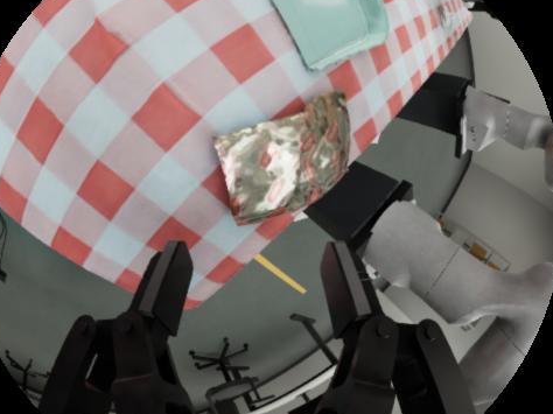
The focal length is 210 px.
Guess how far the shiny snack bag at x=294, y=161 is from the lens.
[A] 12.0 in
[B] 3.8 in
[C] 6.7 in
=> C
aligned with pixel x=228, y=244 within 1.9 in?
[A] No
[B] Yes
=> A
Distance, please: fingertips to pixel x=362, y=243.
[A] 11.1 in
[B] 16.5 in
[C] 5.1 in
[D] 7.5 in
=> A
Am I, at my fingertips, closer than 28 in to pixel x=380, y=187?
[A] Yes
[B] No
=> A
Looking at the image, is the shiny snack bag at x=294, y=161 situated on the gripper's left or right?
[A] right
[B] left
=> A
Is the gripper going to be short of pixel x=228, y=244 even after moving 6 in in the direction it points?
[A] Yes
[B] No
=> B
